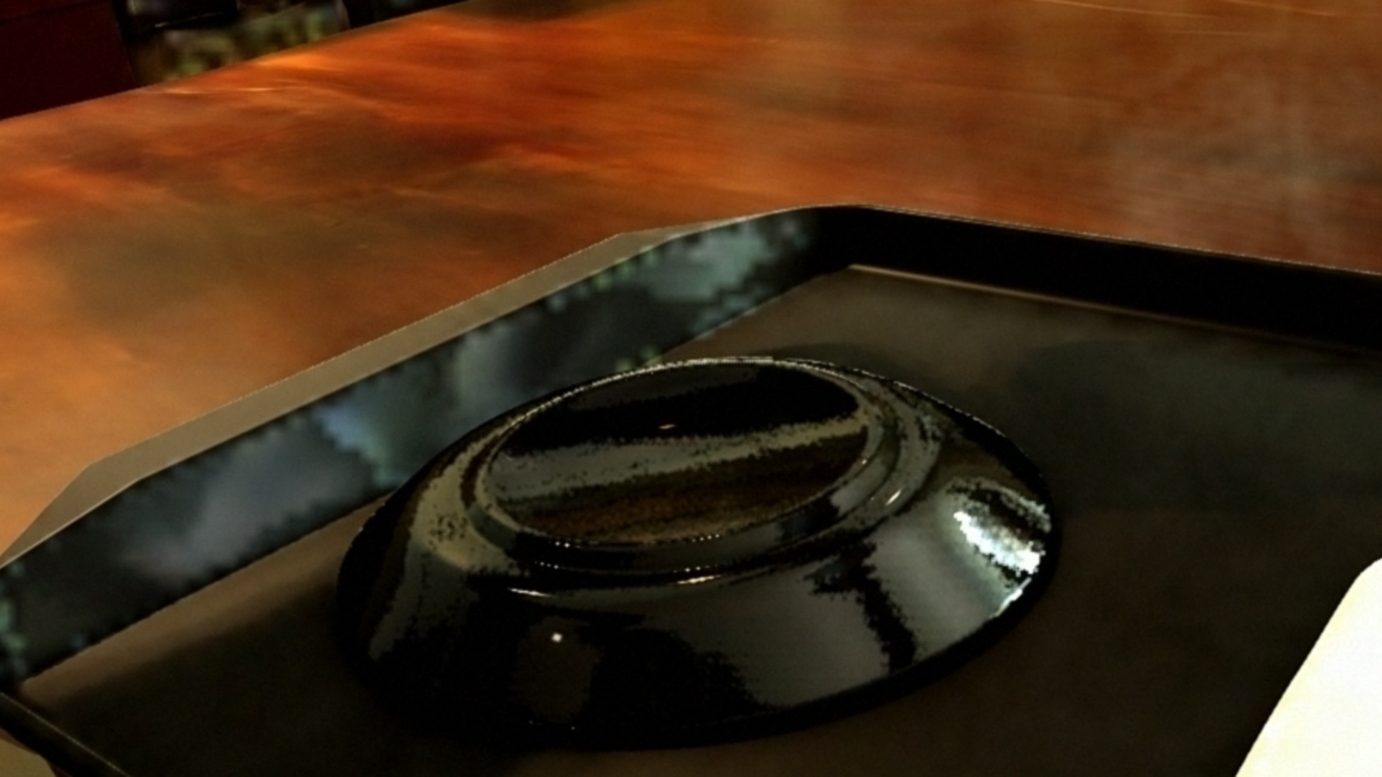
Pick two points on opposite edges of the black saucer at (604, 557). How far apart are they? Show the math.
True size ≈ 14.9 cm
Opposite edges: (336, 602), (1049, 492)
Size in pixels = √((1049 − 336)² + (602 − 492)²) = 721 px
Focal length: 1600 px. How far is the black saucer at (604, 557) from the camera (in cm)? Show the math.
Distance from the camera = focal length × true size ÷ size in pixels = 1600 × 14.9 ÷ 721 = 33.1 cm
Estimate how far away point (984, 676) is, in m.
0.289
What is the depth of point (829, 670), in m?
0.286
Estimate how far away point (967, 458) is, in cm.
33.0
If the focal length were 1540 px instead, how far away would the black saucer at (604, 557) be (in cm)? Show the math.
Distance from the camera = focal length × true size ÷ size in pixels = 1540 × 14.9 ÷ 721 = 31.8 cm
